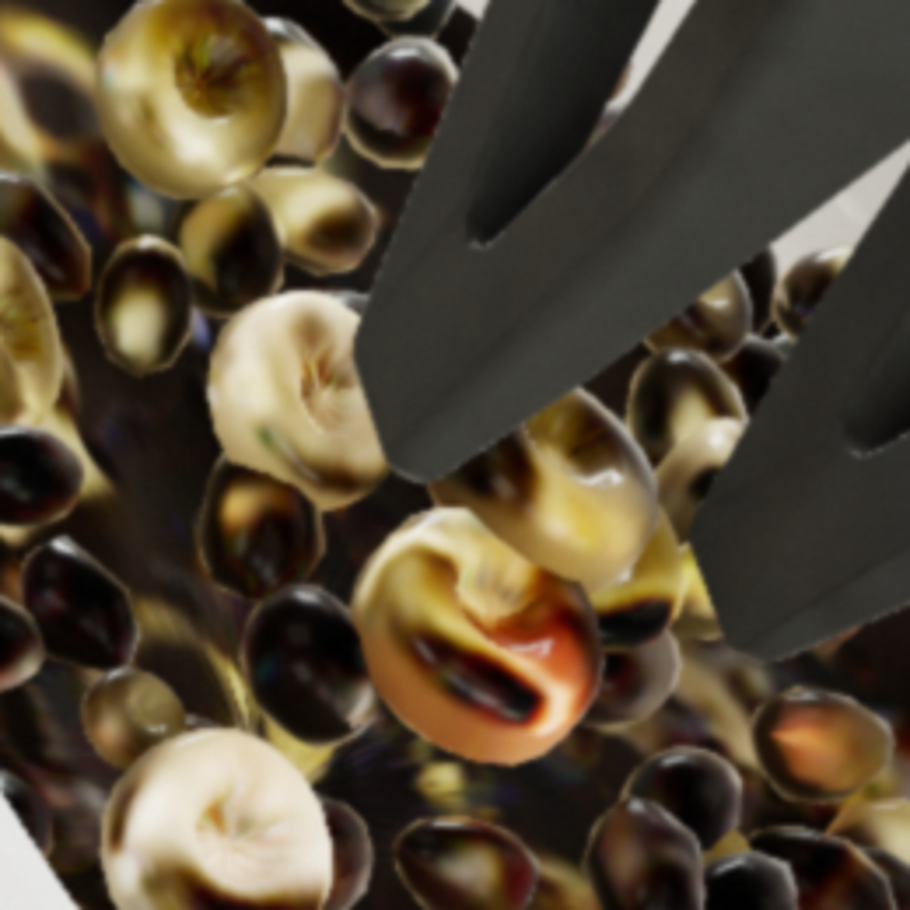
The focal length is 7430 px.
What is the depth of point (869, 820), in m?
0.53
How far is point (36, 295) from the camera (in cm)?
50.9
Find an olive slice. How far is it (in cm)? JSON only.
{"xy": [460, 589], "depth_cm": 49.8}
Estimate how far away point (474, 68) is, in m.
0.49
